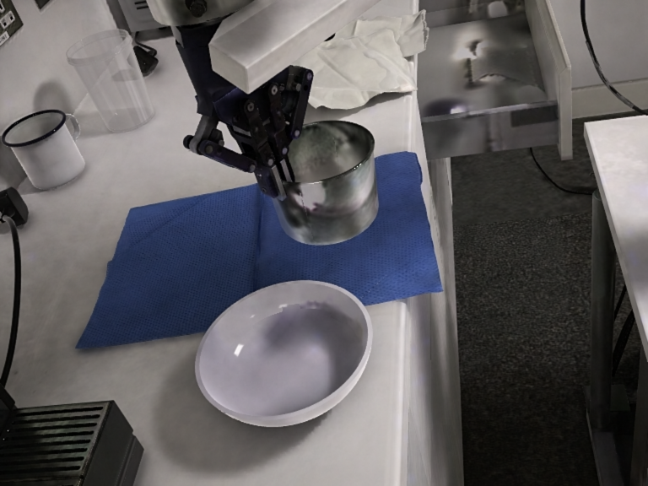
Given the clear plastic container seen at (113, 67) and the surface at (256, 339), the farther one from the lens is the clear plastic container seen at (113, 67).
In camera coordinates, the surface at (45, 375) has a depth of 714 millimeters.
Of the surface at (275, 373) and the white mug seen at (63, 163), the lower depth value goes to the surface at (275, 373).
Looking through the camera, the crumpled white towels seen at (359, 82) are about 1015 millimeters away.
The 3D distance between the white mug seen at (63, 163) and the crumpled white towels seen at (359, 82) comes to 437 millimeters.
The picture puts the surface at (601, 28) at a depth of 2230 millimeters.
